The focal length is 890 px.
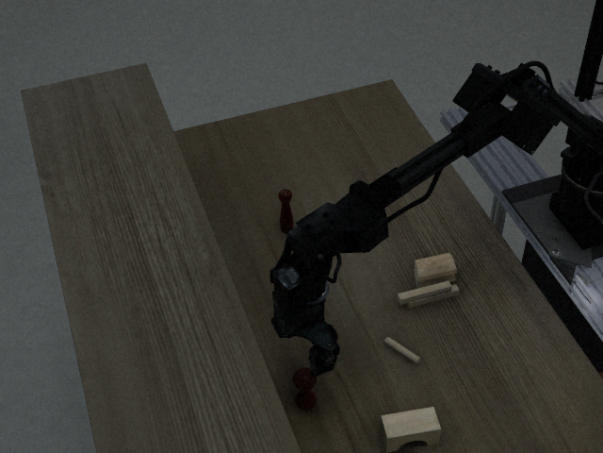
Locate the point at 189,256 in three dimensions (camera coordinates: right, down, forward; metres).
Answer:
(-0.127, 0.034, 1.014)

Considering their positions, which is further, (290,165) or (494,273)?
(290,165)

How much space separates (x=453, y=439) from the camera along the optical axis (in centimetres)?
99.0

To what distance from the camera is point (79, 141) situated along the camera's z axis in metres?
1.164

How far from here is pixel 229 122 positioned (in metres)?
1.394

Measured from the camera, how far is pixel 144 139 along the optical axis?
1162 millimetres

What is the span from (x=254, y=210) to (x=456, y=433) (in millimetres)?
433

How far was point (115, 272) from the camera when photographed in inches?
39.38

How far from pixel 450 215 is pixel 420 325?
0.199 meters

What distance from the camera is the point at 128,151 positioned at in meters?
1.146

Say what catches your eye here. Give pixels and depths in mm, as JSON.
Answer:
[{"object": "dark red knobbed peg", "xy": [308, 395], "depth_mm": 1006}, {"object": "round wooden stick", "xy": [390, 343], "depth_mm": 1076}, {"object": "rectangular wooden block", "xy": [401, 429], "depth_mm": 965}, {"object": "square wooden stick", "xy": [428, 292], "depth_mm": 1114}]

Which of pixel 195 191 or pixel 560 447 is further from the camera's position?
pixel 195 191

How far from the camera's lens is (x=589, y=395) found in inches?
40.32

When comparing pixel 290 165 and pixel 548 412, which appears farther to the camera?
pixel 290 165

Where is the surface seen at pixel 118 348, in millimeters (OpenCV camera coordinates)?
(-190, 126, 925)

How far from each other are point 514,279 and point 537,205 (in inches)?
5.51

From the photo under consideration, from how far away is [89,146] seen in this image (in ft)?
3.790

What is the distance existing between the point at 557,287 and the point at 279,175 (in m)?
0.551
